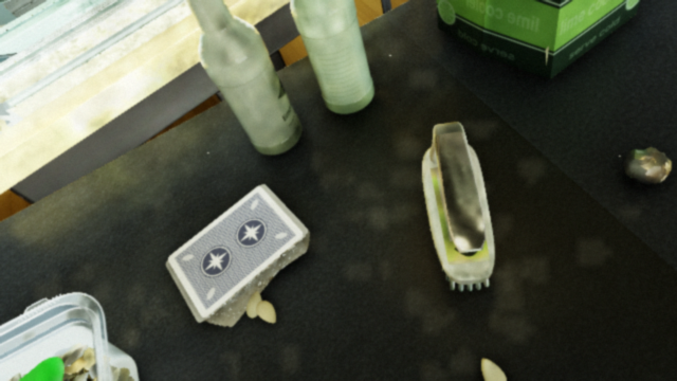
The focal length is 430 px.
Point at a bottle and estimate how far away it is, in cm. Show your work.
Pixel: (274, 118)
Opposite edges: (215, 84), (270, 59)
Size in pixels = √((270 − 215)² + (84 − 59)²) = 60 px
True size ≈ 4.4 cm
Depth = focal length × true size / size in pixels = 430 × 4.4 / 60 = 31.5 cm
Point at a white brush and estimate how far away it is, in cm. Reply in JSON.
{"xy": [468, 211], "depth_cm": 23.2}
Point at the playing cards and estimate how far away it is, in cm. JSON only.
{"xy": [230, 313], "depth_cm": 29.8}
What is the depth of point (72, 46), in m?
0.403
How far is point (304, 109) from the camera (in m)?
0.396
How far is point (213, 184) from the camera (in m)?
0.372
